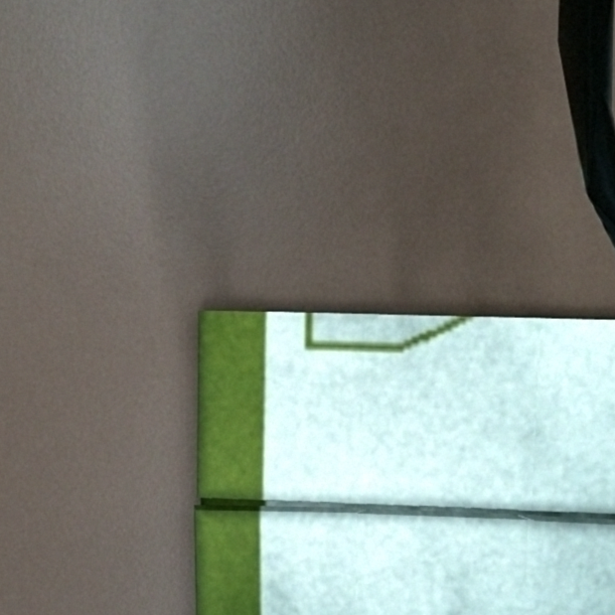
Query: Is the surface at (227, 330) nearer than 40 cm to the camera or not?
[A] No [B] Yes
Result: B
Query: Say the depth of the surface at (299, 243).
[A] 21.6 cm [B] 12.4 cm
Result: A
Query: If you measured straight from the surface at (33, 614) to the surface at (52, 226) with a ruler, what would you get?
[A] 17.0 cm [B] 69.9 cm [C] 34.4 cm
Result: A
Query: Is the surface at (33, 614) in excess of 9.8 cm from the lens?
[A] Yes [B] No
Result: A
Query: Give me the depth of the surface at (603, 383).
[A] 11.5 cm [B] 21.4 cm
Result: B
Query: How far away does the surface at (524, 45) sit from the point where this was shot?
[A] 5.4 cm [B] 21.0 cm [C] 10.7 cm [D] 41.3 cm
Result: B
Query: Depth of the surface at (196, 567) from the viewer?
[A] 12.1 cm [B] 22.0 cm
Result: B
